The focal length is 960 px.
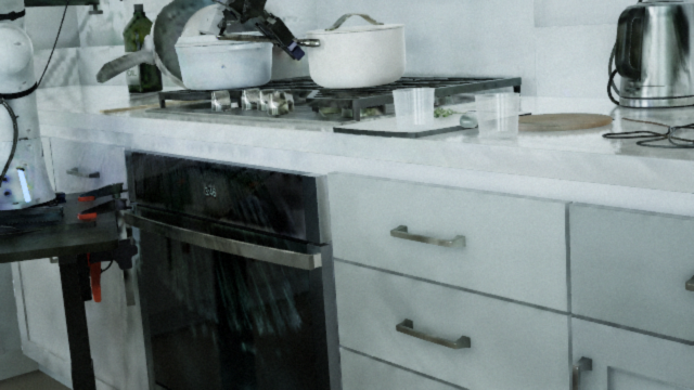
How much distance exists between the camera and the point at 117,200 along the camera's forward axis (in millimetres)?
2061

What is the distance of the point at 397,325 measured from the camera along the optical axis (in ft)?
5.307

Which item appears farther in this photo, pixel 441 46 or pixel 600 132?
pixel 441 46

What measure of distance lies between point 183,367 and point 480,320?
100.5 centimetres

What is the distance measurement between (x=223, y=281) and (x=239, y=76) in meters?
0.524

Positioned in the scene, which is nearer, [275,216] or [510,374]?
[510,374]

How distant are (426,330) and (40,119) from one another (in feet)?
5.024

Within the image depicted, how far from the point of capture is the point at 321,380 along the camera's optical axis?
72.84 inches

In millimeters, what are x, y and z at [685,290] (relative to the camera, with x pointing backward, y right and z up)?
(-1212, 428, -121)

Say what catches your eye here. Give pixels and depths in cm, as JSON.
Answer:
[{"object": "light blue lidded pot", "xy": [255, 70], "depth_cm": 232.1}, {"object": "round wooden board", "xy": [589, 119], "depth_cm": 155.9}, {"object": "cloudy cup", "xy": [418, 106], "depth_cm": 154.9}, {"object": "cream pot", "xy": [334, 56], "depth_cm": 188.2}]

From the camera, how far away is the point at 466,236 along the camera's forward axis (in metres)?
1.495

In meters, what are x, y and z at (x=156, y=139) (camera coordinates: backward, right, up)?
(-2.258, -0.448, 0.131)

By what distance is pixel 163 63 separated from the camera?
9.314 feet

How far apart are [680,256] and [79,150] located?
1.768 m

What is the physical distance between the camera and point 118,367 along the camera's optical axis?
2613 mm

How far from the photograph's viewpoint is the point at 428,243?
1.520m

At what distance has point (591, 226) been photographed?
1.308 meters

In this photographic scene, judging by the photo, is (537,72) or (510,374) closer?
(510,374)
